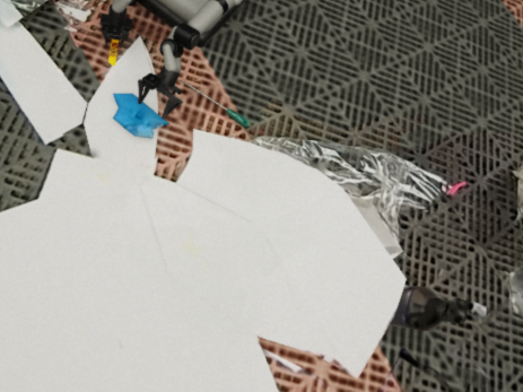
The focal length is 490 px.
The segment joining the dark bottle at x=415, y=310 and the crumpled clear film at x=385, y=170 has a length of 0.5 m.
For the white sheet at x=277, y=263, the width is 0.8 m.
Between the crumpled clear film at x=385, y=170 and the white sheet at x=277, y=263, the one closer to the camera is the white sheet.
